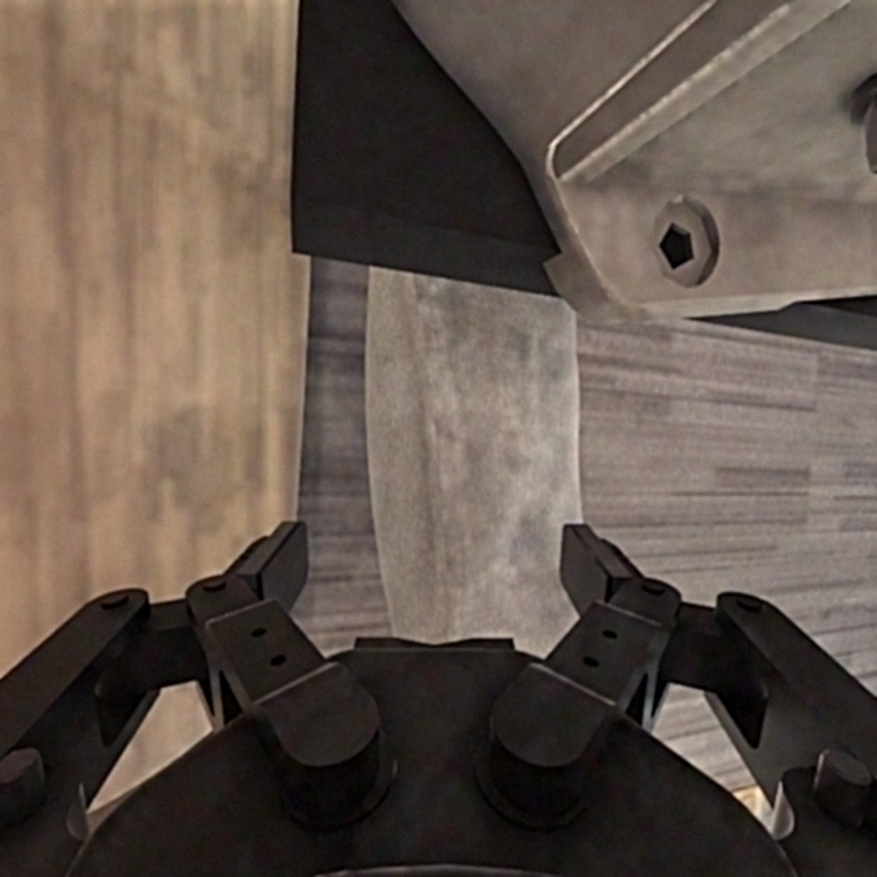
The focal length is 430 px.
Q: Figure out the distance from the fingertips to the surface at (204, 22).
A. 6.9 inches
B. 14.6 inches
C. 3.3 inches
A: A
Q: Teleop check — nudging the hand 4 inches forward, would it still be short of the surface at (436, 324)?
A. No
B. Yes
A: A
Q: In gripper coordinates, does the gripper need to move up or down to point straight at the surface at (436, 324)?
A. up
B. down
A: A
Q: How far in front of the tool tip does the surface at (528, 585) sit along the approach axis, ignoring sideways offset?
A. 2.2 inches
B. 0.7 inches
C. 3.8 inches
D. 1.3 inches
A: D
